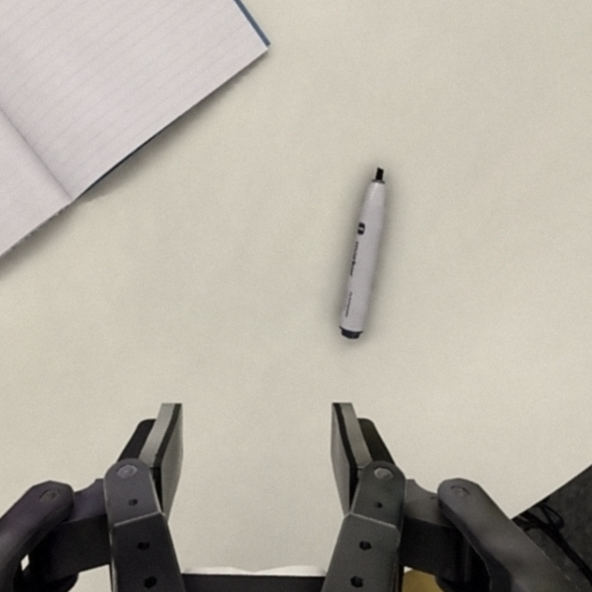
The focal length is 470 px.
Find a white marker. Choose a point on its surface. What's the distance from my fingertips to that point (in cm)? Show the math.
Where the fingertips would meet: pixel (257, 422), depth ≈ 17.4 cm
White marker: pixel (358, 308), depth ≈ 32.6 cm
Forward = object depth - fingertip depth = 32.6 - 17.4 = 15.2 cm
Right of the fingertips ≈ 6.9 cm
Down from the fingertips ≈ -1.7 cm
Straight-line distance = √(forward² + right² + down²) = √(15.2² + 6.9² + (-1.7)²) = 16.8 cm
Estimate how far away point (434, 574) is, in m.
0.12
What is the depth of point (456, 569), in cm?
11.5
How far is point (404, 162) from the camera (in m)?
0.33
